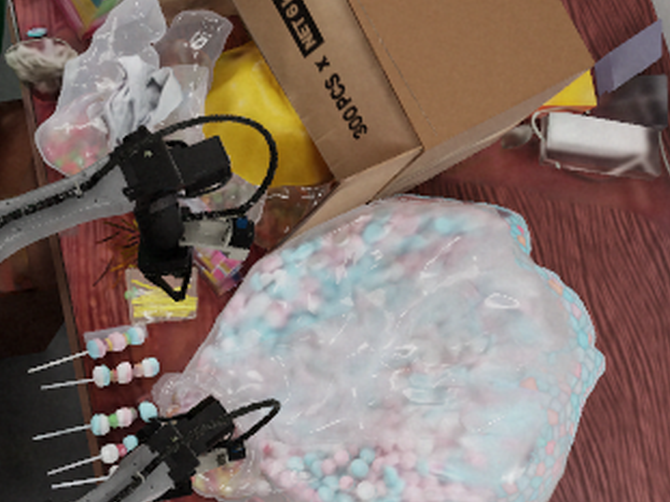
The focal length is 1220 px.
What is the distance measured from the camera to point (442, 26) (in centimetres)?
178.5

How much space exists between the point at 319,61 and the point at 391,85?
12.5 cm

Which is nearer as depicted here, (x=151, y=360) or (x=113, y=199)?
(x=113, y=199)

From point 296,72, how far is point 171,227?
421 millimetres

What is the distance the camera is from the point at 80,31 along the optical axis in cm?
191.8

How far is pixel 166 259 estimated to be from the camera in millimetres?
1493

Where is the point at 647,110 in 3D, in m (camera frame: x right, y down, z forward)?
(0.567, -0.256, 2.259)

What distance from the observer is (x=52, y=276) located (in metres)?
2.25

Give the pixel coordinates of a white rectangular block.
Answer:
(604, 145)

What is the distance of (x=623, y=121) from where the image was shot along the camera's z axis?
2240 millimetres

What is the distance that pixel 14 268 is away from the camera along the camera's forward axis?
7.984ft

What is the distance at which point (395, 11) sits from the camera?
1764 mm

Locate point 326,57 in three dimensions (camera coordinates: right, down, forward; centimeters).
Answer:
(-1.3, -28.4, 178.1)

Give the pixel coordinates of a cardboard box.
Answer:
(375, 1)

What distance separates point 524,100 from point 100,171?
0.72 metres

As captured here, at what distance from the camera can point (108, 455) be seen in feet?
5.69

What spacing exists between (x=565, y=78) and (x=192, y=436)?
80.0 cm
